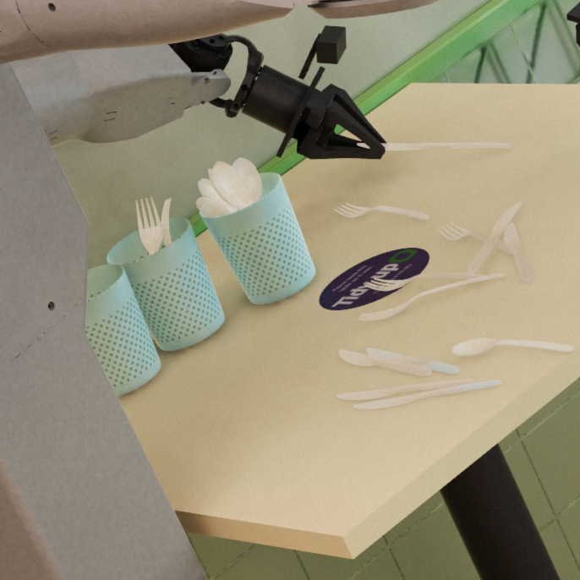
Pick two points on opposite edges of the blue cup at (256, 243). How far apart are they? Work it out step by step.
Actual span ~ 8.2 cm
Edges: (227, 261), (297, 221)
Span in pixels = sqrt((297 - 227)**2 + (261 - 221)**2) = 81 px
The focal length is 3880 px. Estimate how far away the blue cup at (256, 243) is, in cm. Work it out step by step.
Distance = focal length * actual span / span in pixels = 3880 * 8.2 / 81 = 392.8 cm
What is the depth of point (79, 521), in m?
3.432
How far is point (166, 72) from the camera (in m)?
4.030
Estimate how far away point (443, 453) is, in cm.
347.2
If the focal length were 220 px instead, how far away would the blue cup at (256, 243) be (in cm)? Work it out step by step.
Distance = focal length * actual span / span in pixels = 220 * 8.2 / 81 = 22.3 cm
